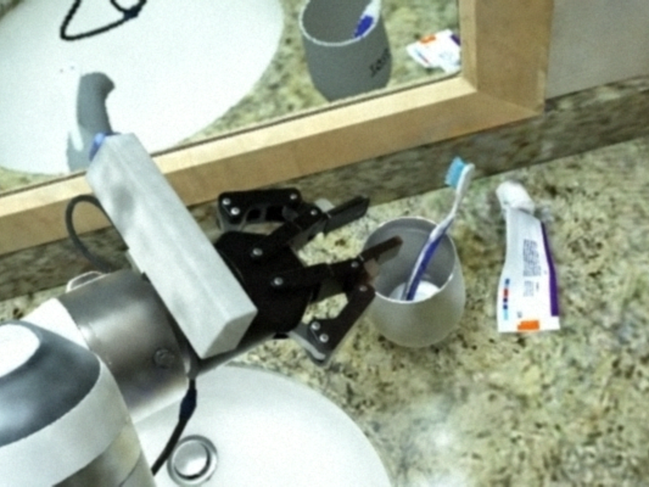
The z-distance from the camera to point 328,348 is 51.6 centimeters.
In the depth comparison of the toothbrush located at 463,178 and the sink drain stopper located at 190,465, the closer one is the toothbrush.
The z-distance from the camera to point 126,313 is 46.7 centimeters.
